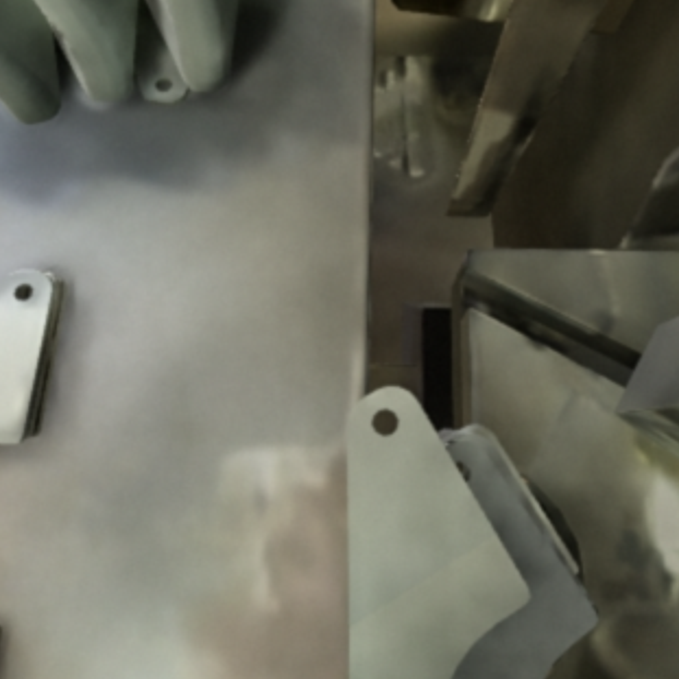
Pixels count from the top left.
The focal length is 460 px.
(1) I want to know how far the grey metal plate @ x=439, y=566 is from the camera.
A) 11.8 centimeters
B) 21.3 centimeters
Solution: A
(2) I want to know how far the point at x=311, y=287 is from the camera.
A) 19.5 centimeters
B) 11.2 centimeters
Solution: A
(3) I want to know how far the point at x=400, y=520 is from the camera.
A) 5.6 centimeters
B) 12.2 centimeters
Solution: B
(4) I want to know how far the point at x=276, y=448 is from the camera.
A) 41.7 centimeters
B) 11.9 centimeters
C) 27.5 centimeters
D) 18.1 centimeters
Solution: D
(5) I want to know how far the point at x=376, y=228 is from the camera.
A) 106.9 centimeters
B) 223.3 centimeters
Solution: A
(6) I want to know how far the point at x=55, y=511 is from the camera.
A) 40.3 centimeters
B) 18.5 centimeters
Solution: B
